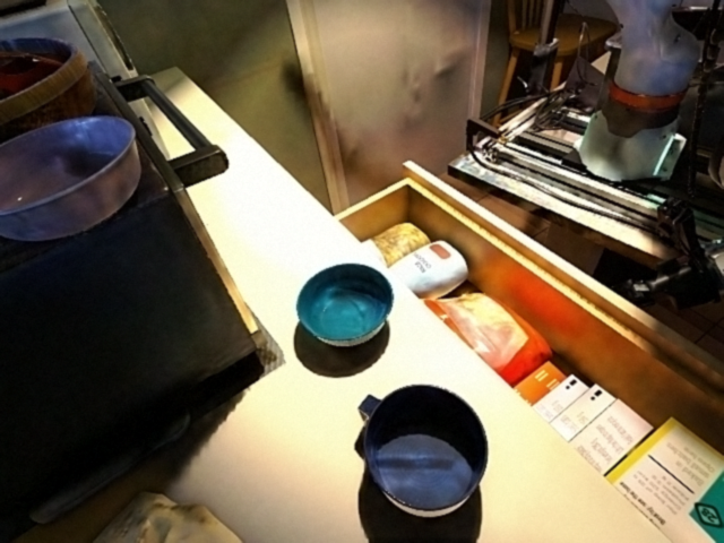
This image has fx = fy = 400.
Input: Tell me how much more distant the spot at pixel <472, 57> is than the round bowl at <65, 186>. I need it in centimeters.
Output: about 156.4 centimetres
Input: Check: the spot at pixel <268, 247> nearer than 130 centimetres to camera? True or false?
Output: true
Input: What is the depth value of the wooden chair at <528, 37>? I need it in centimeters.
Output: about 174.8 centimetres
Input: Find the distance between the spot at pixel <497, 14> and the wooden chair at <528, 37>. I need it in centimeters.
Output: about 18.5 centimetres
Input: From the viewpoint of this shot, is the slim white carton at <571, 423> under 90 centimetres away? True or false?
Output: true
Input: what is distance of the dark blue container at <437, 470> to the camera
I need it in centimeters.
Output: about 37.9 centimetres
